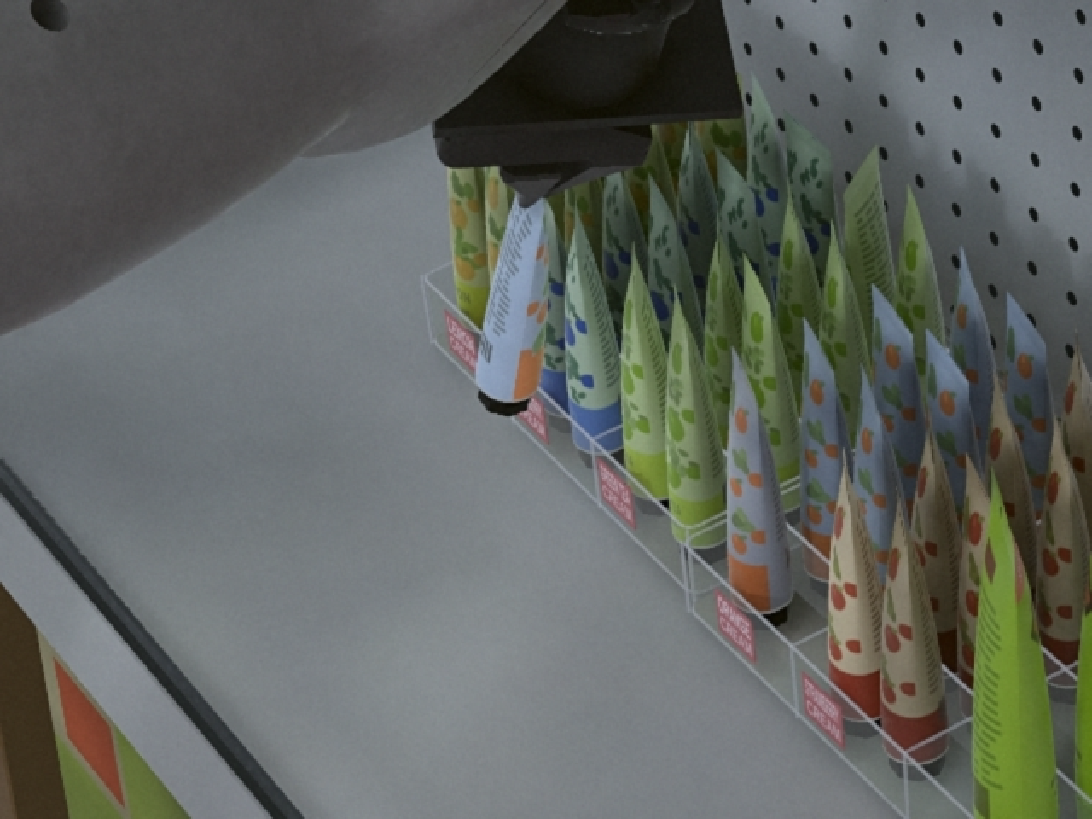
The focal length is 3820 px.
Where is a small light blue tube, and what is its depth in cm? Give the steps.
Pixel: (519, 289)
Edge pixels: (489, 294), (547, 303)
Size in the image = √((547 − 489)² + (303 − 294)²) = 59 px
True size ≈ 2.1 cm
Distance = focal length × true size / size in the image = 3820 × 2.1 / 59 = 136.0 cm
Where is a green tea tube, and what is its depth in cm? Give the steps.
Pixel: (703, 482)
Edge pixels: (665, 406), (712, 404)
Size in the image = √((712 − 665)² + (406 − 404)²) = 47 px
True size ≈ 1.8 cm
Distance = focal length × true size / size in the image = 3820 × 1.8 / 47 = 146.3 cm
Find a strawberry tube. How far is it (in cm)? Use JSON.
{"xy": [918, 712], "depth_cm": 134.5}
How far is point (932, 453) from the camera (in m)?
1.365
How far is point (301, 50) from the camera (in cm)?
98.4
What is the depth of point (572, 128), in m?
1.238
